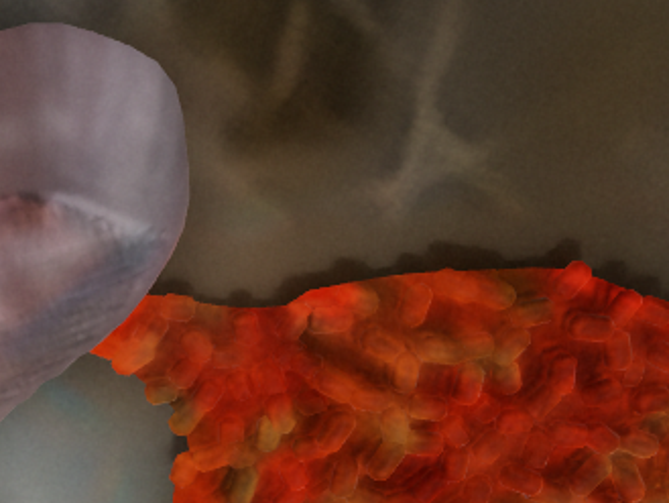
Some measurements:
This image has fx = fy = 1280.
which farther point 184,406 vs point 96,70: Point 184,406.
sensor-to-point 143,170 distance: 16cm.
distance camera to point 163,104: 16cm.
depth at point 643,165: 18cm.
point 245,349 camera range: 18cm.
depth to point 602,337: 18cm.
